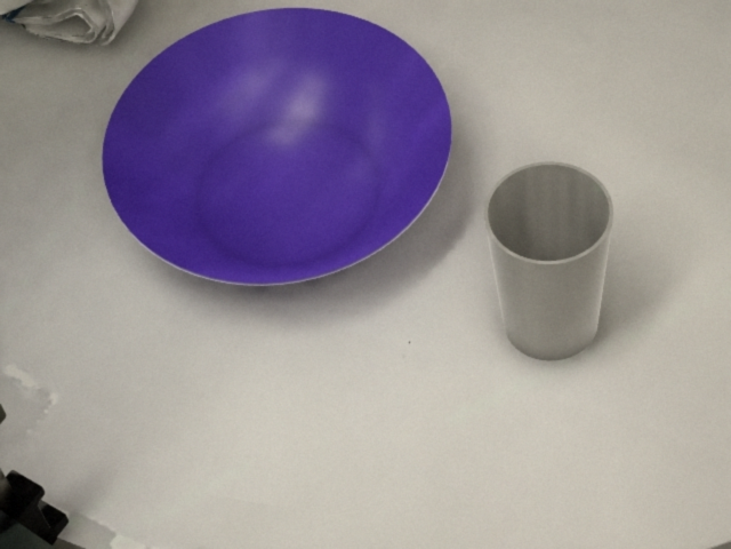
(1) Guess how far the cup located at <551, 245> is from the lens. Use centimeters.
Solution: I'd estimate 105.4 cm.
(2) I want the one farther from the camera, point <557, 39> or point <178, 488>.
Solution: Point <557, 39> sits farther back.
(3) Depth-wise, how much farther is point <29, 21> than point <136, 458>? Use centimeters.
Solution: 18.2 cm behind.
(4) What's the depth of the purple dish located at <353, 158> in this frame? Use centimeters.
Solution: 114.3 cm or so.
